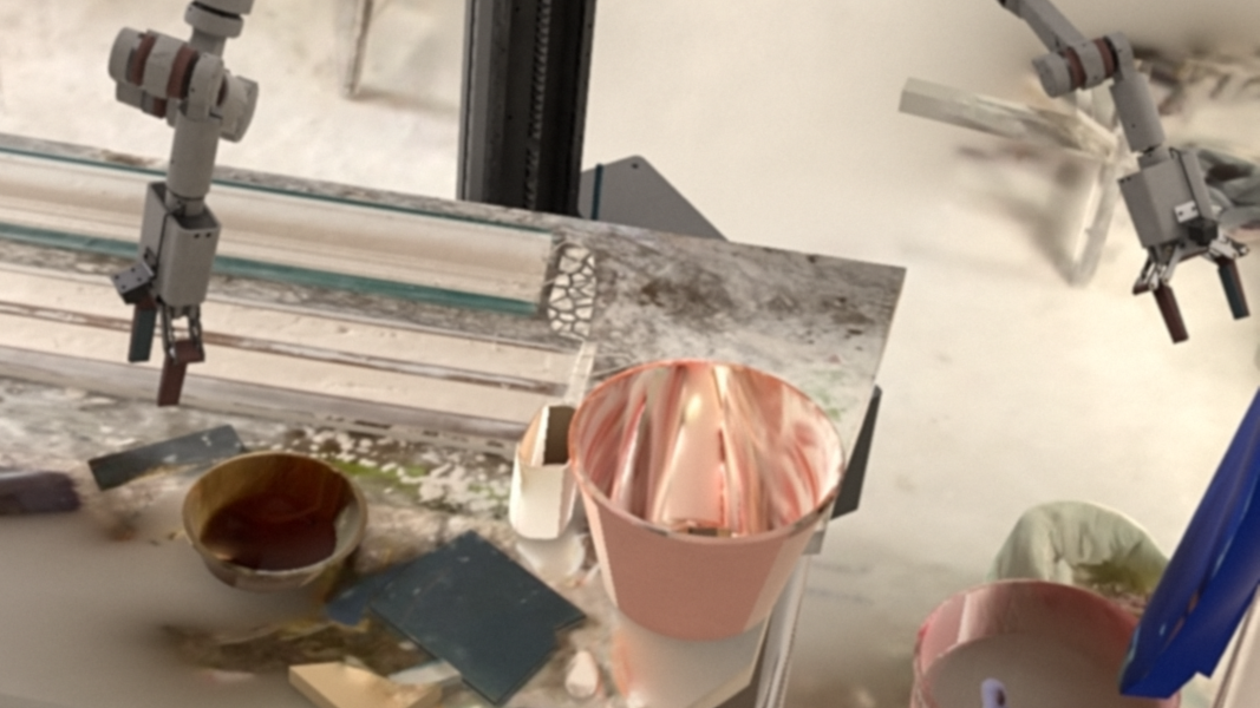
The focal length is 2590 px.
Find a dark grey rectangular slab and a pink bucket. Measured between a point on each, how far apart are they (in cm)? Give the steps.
Dark grey rectangular slab: pixel (134, 461), depth: about 254.0 cm
Pink bucket: pixel (638, 450), depth: about 247.4 cm
Offset in the image plane: about 49.2 cm
Depth offset = 254.0 - 247.4 = 6.6 cm
Distance = sqrt(offset in the image plane^2 + depth offset^2) = sqrt(49.2^2 + 6.6^2) = 49.6 cm
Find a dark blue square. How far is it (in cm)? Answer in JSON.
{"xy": [465, 576], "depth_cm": 244.9}
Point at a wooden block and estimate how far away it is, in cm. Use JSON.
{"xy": [370, 706], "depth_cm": 230.4}
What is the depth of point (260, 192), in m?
2.838
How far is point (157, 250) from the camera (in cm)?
234.4
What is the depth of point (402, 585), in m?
2.436
